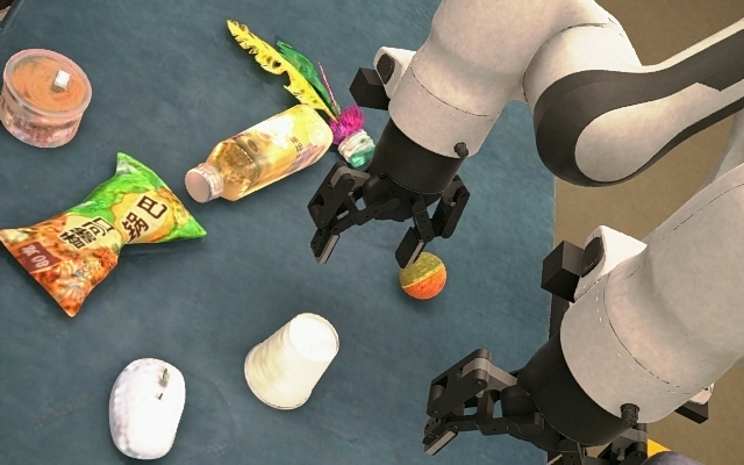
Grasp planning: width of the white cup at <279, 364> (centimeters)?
6.5 centimeters.
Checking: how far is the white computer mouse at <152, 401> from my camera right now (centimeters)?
100.6 centimeters.
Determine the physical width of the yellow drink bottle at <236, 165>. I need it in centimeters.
6.8 centimeters.
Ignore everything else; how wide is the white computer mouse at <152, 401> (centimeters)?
6.6 centimeters.
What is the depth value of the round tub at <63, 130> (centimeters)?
114.2 centimeters.
